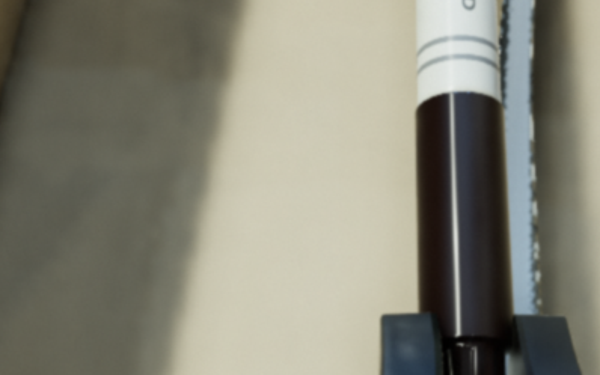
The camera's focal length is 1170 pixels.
Input: Please determine whether the spot at (472, 176) is closer to the camera than the spot at (130, 247). Return a boolean.
Output: true
Input: Which one is closer to the lens, the spot at (532, 56) or the marker at (443, 35), in this image?
Output: the marker at (443, 35)
Input: please estimate depth for the spot at (356, 195)
Output: 0.202 m
Input: Depth-wise, the spot at (433, 314) or the spot at (217, 354): which comes first?
Output: the spot at (433, 314)
Input: For this image, determine the depth of the spot at (15, 97).
Output: 0.217 m
Input: What is the Euclidean distance between the marker at (443, 35) and the spot at (130, 247)?
Output: 0.071 m
